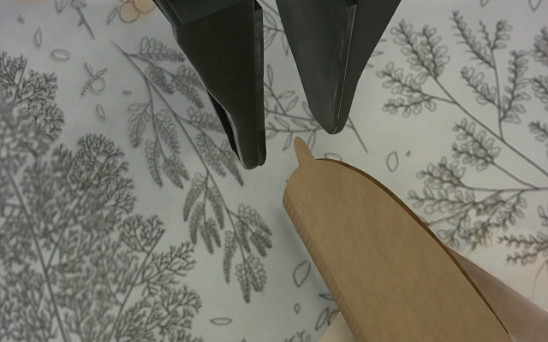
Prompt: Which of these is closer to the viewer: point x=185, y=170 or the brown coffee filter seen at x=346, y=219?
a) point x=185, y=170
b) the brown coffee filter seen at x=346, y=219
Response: b

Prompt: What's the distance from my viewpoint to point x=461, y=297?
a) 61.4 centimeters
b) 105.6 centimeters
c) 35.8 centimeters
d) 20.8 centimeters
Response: c

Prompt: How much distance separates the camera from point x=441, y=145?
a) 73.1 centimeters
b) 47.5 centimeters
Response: b

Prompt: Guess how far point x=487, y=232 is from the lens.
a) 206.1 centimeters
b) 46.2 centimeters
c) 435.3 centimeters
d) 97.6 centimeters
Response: b

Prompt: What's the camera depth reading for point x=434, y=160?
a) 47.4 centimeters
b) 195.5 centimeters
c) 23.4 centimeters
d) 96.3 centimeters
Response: a

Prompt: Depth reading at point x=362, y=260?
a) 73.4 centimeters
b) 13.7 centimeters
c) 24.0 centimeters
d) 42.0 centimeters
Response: d

